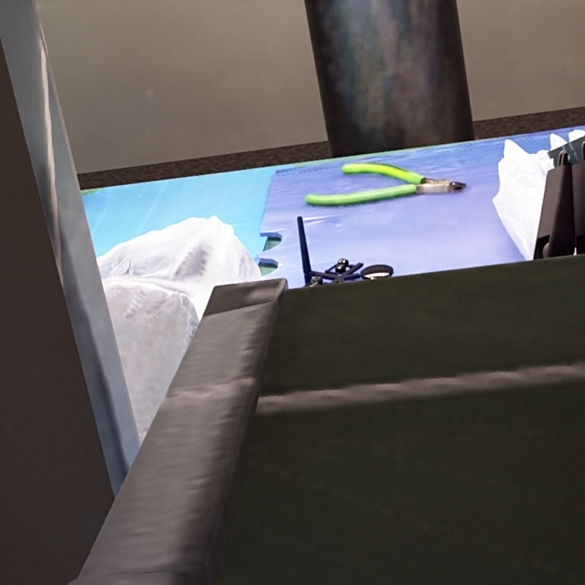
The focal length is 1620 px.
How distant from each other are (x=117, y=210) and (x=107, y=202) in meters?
0.03

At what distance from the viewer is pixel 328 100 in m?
1.48

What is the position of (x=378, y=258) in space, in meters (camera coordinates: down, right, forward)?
(-0.024, 0.059, 1.123)

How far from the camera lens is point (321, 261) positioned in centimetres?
113.6

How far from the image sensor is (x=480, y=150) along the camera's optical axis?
129.6 centimetres

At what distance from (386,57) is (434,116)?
7.2 centimetres

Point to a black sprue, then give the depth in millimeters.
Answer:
(340, 270), 1080 millimeters

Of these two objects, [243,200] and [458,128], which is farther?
[458,128]

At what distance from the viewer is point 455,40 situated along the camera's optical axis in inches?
57.35

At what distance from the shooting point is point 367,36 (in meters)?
1.42

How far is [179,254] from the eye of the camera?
95.9 centimetres

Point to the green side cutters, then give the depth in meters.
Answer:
(452,187), 1.215 meters

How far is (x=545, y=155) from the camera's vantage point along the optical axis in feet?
3.77

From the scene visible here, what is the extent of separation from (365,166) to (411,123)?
17.5cm

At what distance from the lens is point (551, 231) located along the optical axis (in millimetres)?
853

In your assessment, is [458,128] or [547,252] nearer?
[547,252]

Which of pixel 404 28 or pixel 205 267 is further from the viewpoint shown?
pixel 404 28

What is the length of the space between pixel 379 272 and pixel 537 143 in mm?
278

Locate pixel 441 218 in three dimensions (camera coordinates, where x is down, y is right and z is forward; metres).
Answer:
(-0.054, 0.108, 1.173)
